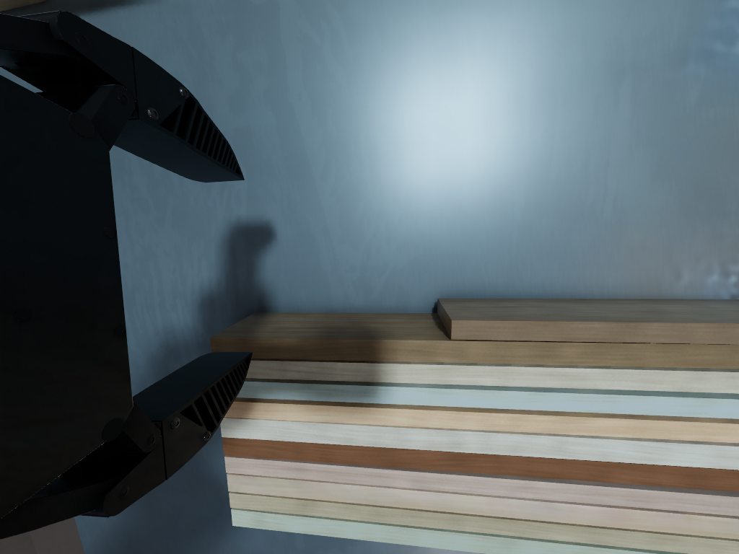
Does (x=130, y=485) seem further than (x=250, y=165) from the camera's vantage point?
No

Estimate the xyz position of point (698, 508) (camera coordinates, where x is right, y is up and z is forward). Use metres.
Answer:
(0.205, -0.144, 0.171)

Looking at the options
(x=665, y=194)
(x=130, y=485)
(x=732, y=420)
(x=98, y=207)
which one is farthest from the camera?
(x=665, y=194)

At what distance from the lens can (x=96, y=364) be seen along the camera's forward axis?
0.063 m

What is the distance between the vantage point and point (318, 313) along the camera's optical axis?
0.787 ft

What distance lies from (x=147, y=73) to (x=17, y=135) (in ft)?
0.194

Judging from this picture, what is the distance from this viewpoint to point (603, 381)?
0.165 m

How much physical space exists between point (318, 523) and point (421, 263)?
209 millimetres

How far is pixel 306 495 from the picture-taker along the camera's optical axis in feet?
0.652

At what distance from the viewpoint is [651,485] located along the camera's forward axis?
0.176m

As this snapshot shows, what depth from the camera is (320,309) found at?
24.2cm

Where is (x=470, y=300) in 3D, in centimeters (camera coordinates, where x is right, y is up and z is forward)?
(8.0, -1.9, 21.9)

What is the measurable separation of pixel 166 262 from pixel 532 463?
328mm

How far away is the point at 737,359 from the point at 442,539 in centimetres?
21.2

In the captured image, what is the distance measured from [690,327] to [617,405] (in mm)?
59

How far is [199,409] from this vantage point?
12.0 centimetres

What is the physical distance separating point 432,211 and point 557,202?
0.307ft

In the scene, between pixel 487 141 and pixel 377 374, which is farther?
pixel 487 141

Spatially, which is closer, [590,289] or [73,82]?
[73,82]

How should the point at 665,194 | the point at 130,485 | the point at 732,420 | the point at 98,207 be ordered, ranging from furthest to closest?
the point at 665,194 → the point at 732,420 → the point at 130,485 → the point at 98,207

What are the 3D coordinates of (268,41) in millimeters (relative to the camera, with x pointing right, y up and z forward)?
(-79, 183, 213)

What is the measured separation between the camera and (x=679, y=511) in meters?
0.174

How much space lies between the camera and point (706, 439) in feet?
0.539
